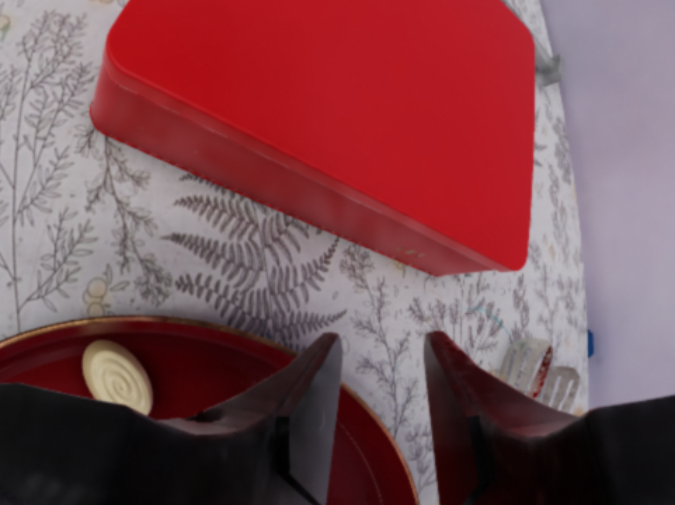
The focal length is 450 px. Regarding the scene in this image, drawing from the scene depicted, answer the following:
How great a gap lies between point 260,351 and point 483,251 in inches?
4.94

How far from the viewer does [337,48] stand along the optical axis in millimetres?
187

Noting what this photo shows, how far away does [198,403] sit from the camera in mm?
201

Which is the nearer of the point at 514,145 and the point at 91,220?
the point at 91,220

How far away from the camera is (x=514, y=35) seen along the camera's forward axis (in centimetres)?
28.2

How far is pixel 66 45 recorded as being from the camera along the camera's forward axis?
0.178m

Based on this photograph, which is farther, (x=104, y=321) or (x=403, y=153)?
(x=403, y=153)

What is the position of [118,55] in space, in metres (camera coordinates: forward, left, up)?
(0.133, 0.077, 0.066)

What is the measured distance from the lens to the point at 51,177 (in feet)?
0.571

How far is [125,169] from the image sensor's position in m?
0.195

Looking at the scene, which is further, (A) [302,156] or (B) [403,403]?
(B) [403,403]

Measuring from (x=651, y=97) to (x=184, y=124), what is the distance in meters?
0.458

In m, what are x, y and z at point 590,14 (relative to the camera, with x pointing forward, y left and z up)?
(0.421, -0.298, 0.282)

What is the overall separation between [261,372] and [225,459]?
0.171 meters

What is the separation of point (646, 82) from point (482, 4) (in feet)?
0.849

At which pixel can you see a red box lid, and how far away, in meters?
(423, 52), 0.220 meters

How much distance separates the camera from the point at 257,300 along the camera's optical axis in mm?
229

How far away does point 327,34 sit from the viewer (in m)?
0.185
